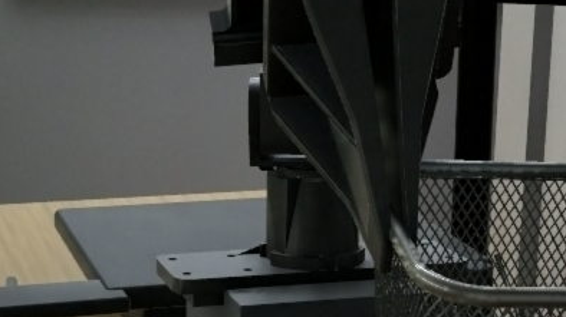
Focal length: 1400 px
Please tell me the depth of the surface at (349, 19) as seen from the camera.
0.389m
Find the depth of the surface at (346, 283).
0.898m
Which is further off, the surface at (477, 224) or the surface at (265, 121)?
the surface at (477, 224)
If I'm looking through this camera, how far away is the surface at (481, 60)?
1.378m
What is the true 3D distance from the surface at (480, 43) to the surface at (481, 60)?
0.017m
I need the actual distance from the surface at (265, 121) to the surface at (191, 283), not the on-screen one.
0.111m
Estimate the distance that separates the surface at (477, 224) and the surface at (346, 283).
0.531m
